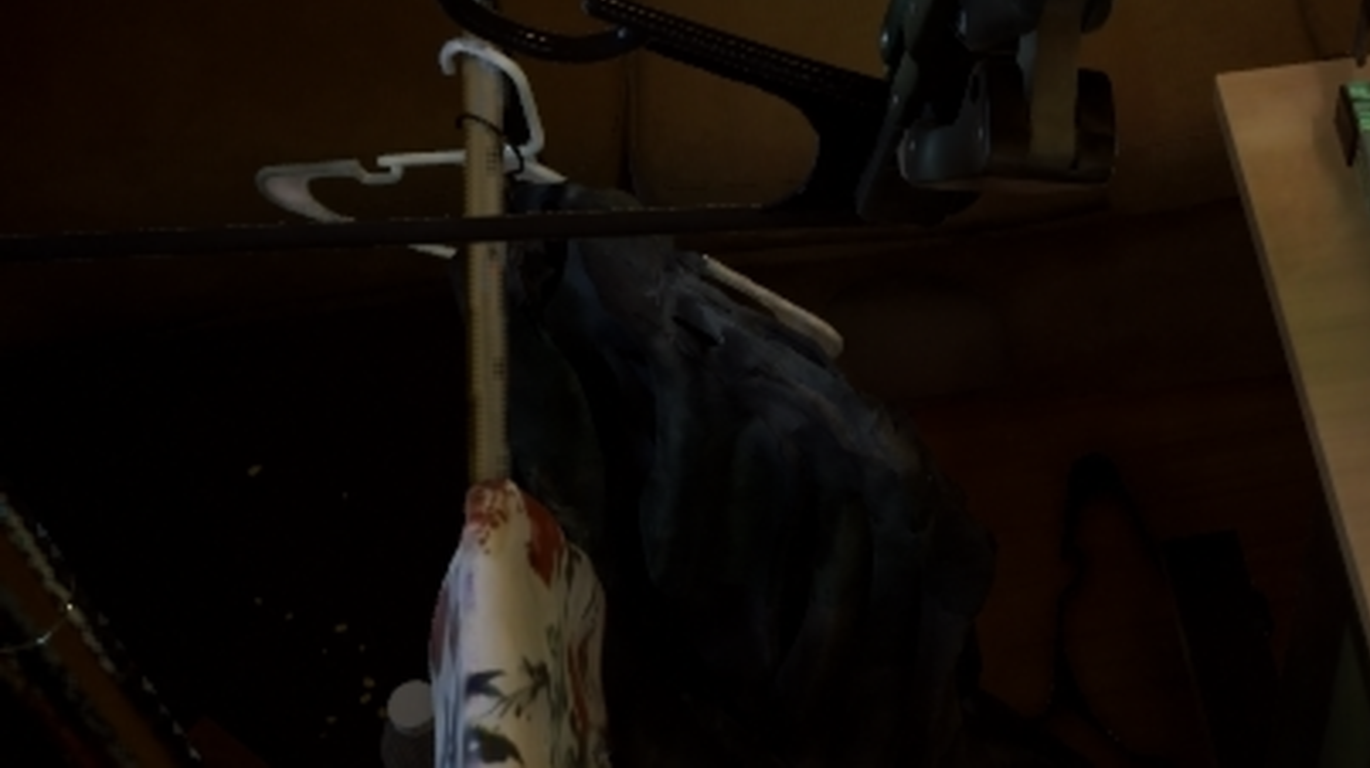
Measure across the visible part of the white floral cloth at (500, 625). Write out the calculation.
True size ≈ 9.5 cm
Endpoints: (432, 629), (604, 620)
Apparent size = √((604 − 432)² + (629 − 620)²) = 172 px
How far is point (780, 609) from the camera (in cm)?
153.8
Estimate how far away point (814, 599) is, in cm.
155.5
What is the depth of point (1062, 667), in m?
2.07
